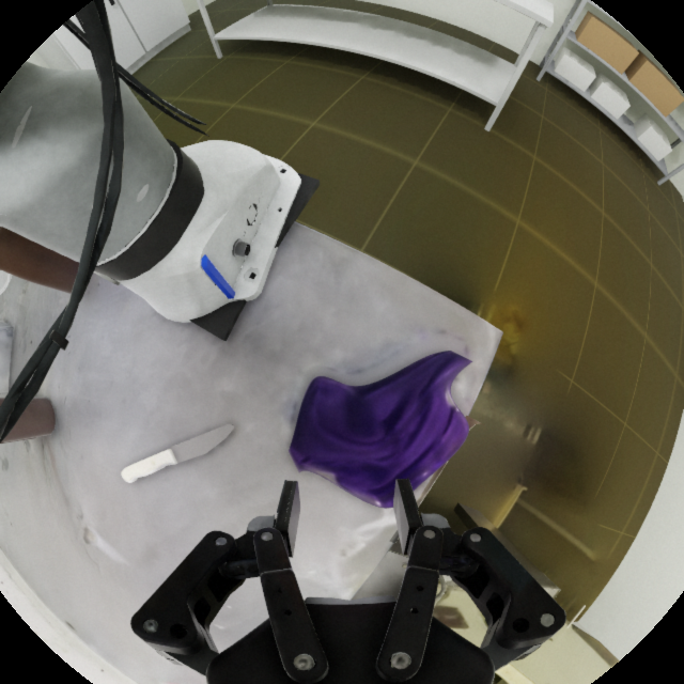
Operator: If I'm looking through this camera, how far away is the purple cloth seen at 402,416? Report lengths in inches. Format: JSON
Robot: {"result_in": 10.3}
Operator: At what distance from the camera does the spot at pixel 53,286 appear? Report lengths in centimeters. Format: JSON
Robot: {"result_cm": 23.6}
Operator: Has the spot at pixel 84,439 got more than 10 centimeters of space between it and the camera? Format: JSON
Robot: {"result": true}
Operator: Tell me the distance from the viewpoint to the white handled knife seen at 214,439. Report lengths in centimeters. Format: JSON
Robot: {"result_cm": 26.4}
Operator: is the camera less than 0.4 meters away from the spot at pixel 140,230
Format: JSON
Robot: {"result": true}
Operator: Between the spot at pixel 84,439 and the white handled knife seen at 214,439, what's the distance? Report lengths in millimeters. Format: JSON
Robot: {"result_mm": 216}
